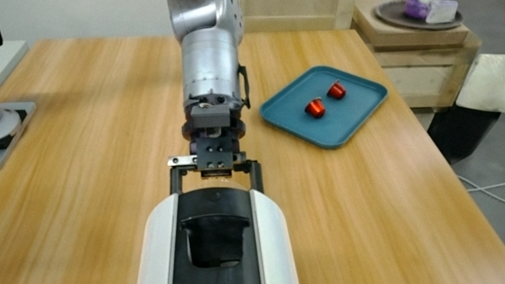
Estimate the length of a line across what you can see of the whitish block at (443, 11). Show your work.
Physical size: about 8.5 cm
Opposite edges: (428, 12), (455, 11)
Size in the image = sqrt((455 - 428)^2 + (12 - 11)^2) = 27 px
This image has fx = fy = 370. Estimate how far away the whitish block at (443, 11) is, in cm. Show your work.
Distance from the camera = focal length * physical size / size in the image = 370 * 8.5 / 27 = 116.5 cm
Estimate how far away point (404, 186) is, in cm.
54.3
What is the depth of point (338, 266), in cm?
44.6
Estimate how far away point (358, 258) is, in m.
0.45
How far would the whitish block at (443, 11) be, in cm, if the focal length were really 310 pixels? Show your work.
Distance from the camera = focal length * physical size / size in the image = 310 * 8.5 / 27 = 97.6 cm
